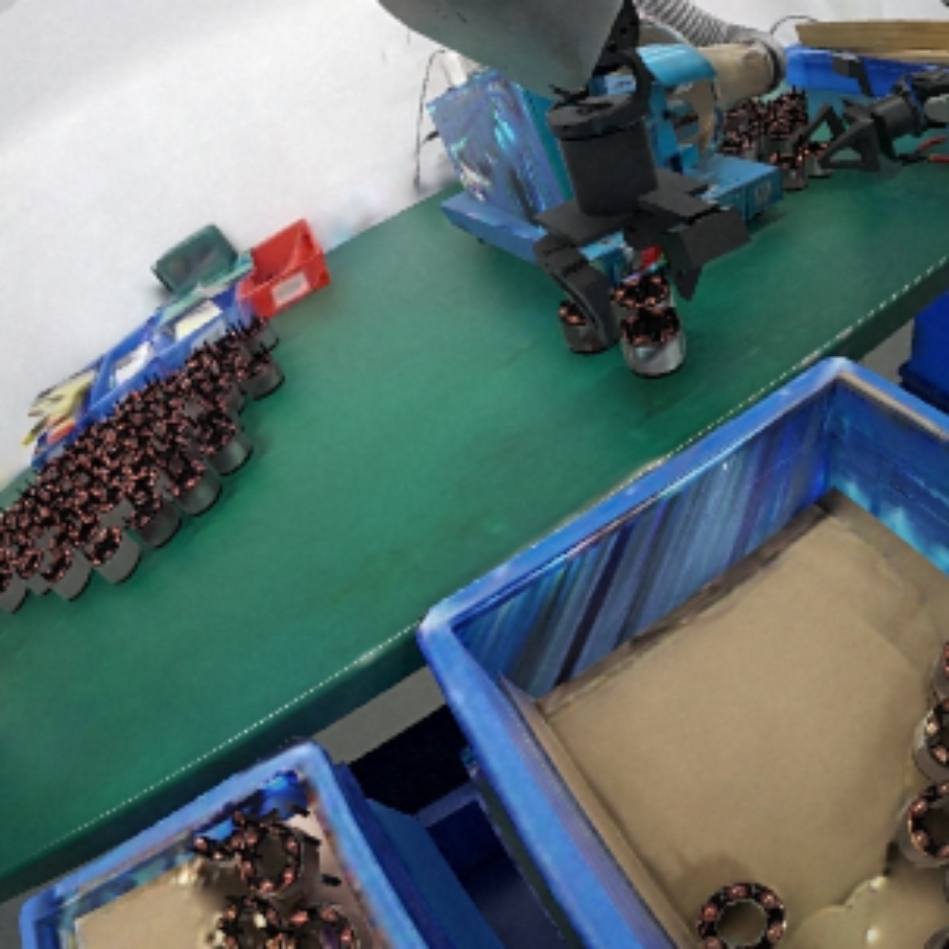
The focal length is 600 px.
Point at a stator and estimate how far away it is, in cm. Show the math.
Location: (659, 349)
Opposite edges: (620, 342), (685, 342)
Size in the image = 685 - 620 = 65 px
Actual size: about 4.9 cm
Depth = focal length * actual size / size in the image = 600 * 4.9 / 65 = 45.2 cm
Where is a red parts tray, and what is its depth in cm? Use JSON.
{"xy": [270, 289], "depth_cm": 78.6}
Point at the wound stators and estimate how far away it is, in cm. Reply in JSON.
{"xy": [292, 938], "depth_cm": 24.1}
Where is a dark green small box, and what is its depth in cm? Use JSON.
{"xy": [173, 264], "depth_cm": 76.2}
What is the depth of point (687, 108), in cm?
50.3
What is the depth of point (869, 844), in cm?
27.1
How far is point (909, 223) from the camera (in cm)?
50.6
